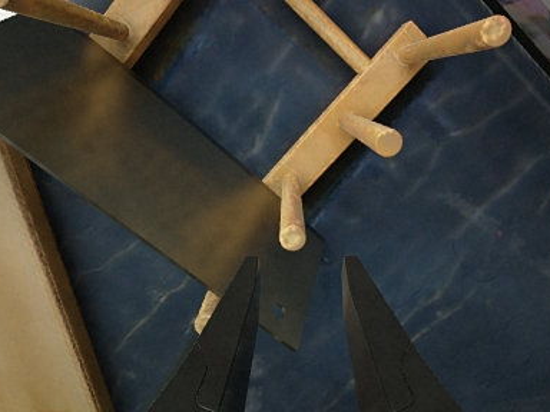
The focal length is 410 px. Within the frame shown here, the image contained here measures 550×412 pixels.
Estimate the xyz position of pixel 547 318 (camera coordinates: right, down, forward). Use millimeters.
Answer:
(179, 74, 259)

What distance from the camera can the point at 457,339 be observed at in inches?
10.42

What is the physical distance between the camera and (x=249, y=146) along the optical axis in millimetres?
231

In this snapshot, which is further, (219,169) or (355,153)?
(355,153)

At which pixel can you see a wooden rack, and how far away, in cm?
(294, 168), 21.8 cm

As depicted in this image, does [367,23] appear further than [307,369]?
No

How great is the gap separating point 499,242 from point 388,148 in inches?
6.42

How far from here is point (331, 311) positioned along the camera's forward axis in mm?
260

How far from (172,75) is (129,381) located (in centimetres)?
20.2

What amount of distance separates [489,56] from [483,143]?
4.7 cm

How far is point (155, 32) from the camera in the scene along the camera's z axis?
0.21 metres

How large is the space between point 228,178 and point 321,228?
2.82 inches

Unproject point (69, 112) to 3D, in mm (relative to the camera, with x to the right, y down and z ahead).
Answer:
(-80, -37, 163)

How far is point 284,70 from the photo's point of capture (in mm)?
219

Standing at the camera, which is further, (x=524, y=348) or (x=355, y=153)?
(x=524, y=348)

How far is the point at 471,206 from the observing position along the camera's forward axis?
0.24 metres

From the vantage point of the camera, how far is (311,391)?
0.913 feet

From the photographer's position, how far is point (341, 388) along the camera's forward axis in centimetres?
27.7
